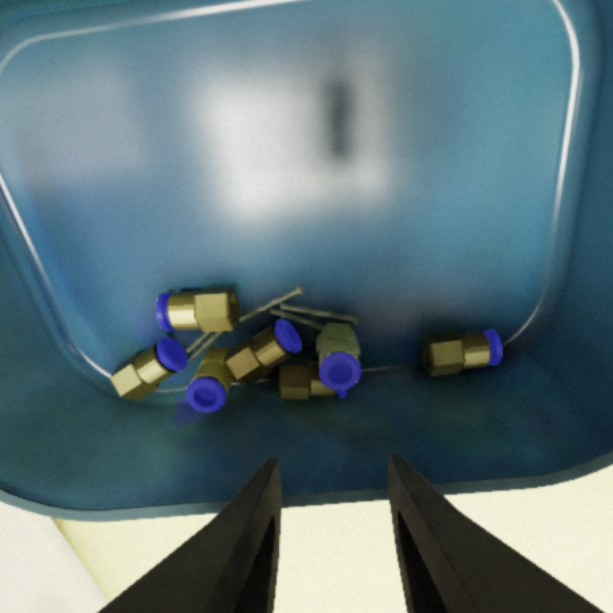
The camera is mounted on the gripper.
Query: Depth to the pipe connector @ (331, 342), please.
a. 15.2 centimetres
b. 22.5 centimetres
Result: a
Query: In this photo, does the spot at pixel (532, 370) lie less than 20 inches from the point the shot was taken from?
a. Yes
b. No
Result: a
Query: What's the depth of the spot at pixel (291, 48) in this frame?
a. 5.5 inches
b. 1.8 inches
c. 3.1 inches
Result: a
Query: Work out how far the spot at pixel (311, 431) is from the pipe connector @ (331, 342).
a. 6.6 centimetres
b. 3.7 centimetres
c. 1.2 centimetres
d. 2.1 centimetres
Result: b
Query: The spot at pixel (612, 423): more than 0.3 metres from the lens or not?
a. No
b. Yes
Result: a
